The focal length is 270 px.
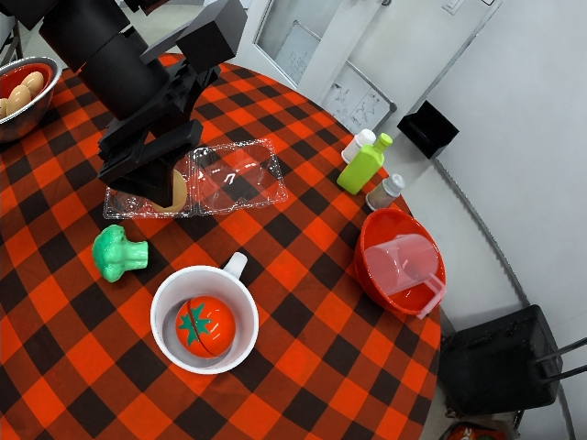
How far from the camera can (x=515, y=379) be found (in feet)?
2.379

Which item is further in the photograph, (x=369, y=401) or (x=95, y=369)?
(x=369, y=401)

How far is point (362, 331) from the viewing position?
0.329 metres

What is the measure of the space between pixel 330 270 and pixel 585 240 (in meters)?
1.121

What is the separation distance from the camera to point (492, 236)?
3.153 ft

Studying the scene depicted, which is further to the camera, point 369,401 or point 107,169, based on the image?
point 369,401

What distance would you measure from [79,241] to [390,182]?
446 millimetres

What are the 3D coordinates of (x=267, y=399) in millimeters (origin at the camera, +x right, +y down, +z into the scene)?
(-28, 190, 243)

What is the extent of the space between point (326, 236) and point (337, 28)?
3.721 feet

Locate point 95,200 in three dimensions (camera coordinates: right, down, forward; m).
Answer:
(-0.248, -0.025, 0.277)

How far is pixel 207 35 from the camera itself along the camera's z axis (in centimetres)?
11.4

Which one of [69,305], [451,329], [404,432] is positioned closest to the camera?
[69,305]

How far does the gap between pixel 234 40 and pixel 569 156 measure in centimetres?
116.1

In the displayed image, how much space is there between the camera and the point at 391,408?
280 mm

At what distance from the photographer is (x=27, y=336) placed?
0.542ft

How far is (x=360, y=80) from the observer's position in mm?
1222

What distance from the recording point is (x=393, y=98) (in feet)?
3.778
